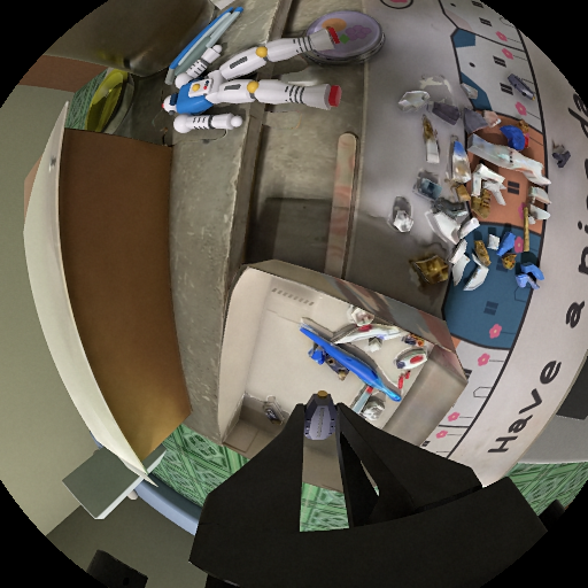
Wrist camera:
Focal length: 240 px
<question>What's the range from the camera to the white flat panel seen at <41, 246> (millimeters)?</question>
<answer>around 108 millimetres</answer>
<question>Estimate how far the point at <369, 403> lies from the cardboard box seen at <103, 301> in the physical scene. In millimeters, please.</question>
<answer>around 237 millimetres</answer>
<question>Depth to the cardboard box seen at <103, 301>, please. In millimeters, please.</question>
<answer>around 136 millimetres</answer>
<question>Report the depth value at the point at <392, 393>. In millimeters, please.</question>
<answer>around 185 millimetres</answer>
